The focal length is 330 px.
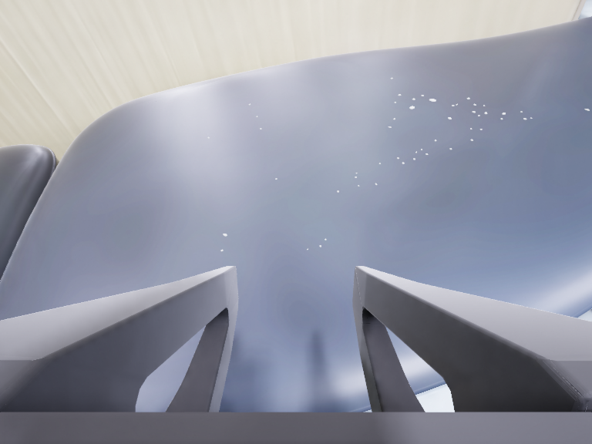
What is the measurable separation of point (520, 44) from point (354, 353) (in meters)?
0.360

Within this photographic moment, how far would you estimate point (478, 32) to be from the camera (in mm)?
463

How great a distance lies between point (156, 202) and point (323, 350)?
170 millimetres

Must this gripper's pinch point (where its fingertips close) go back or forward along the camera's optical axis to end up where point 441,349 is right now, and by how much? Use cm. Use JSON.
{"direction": "back", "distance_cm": 5.8}

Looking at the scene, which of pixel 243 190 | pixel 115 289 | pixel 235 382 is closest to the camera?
pixel 235 382

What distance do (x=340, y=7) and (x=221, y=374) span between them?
45.3 centimetres

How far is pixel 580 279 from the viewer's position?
168mm

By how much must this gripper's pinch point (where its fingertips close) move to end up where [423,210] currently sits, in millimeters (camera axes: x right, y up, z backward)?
(82, 28, -107)

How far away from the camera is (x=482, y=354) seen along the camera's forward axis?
37 mm

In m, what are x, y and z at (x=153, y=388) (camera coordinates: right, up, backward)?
(-0.071, -0.083, -0.163)

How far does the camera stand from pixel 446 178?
0.227 meters

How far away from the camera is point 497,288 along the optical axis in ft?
0.559

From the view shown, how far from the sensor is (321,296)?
18.2 centimetres

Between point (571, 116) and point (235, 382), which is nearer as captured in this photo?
point (235, 382)

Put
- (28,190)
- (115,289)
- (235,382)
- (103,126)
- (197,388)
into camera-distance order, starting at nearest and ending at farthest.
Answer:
(197,388)
(235,382)
(115,289)
(28,190)
(103,126)

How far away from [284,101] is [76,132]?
33.1cm

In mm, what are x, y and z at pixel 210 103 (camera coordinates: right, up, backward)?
(-89, 123, -344)

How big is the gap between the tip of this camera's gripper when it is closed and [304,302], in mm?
81

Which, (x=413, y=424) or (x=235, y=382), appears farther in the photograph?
(x=235, y=382)

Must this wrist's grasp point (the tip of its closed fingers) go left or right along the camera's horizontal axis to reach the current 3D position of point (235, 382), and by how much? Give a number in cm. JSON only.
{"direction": "left", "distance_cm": 2.9}

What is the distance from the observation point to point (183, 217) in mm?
238

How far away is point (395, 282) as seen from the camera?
2.74 inches

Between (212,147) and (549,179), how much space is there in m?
0.253

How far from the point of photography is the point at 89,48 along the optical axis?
39.6 cm

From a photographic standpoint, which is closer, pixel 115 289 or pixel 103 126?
pixel 115 289

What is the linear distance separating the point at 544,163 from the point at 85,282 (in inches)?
12.33

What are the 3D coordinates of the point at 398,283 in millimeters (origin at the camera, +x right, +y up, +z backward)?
(21, -13, -68)
